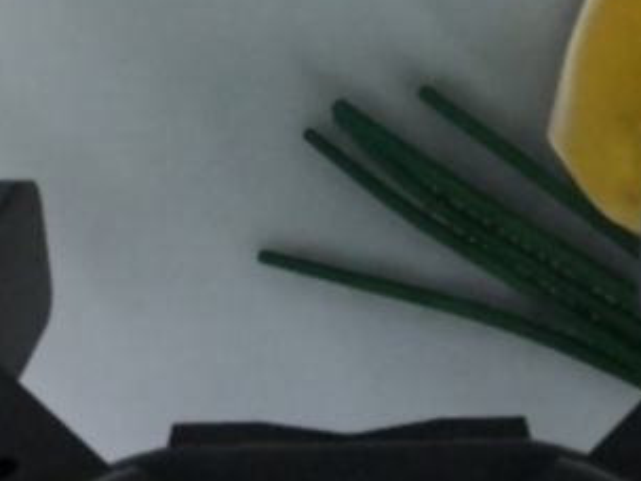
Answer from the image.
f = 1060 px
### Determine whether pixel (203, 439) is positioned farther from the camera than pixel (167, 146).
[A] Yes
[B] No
[B] No

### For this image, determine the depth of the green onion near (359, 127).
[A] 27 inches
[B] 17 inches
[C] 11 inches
[C] 11 inches

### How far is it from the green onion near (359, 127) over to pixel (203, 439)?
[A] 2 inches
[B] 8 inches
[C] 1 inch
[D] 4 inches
[B] 8 inches

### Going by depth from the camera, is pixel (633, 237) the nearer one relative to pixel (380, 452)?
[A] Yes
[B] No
[B] No

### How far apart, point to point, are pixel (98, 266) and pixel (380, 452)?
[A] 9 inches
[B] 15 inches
[A] 9 inches

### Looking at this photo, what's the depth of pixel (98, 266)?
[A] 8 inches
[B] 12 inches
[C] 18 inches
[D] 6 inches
[B] 12 inches

